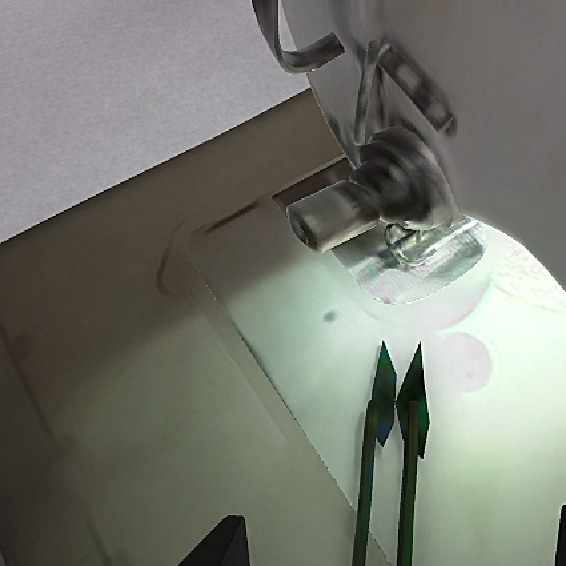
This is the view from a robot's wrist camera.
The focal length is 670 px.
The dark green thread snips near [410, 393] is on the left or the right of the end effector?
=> Right.
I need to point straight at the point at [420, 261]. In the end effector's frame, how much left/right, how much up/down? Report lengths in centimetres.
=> Move 1.8 centimetres right and 2.2 centimetres down.
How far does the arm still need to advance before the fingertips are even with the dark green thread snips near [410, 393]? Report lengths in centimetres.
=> Close to 13.6 centimetres.
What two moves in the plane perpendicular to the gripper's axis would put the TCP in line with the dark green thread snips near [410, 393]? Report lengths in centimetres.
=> Go 1.3 centimetres right and 5.9 centimetres down.
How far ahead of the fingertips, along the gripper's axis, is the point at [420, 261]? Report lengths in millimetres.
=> Estimated 180 millimetres.
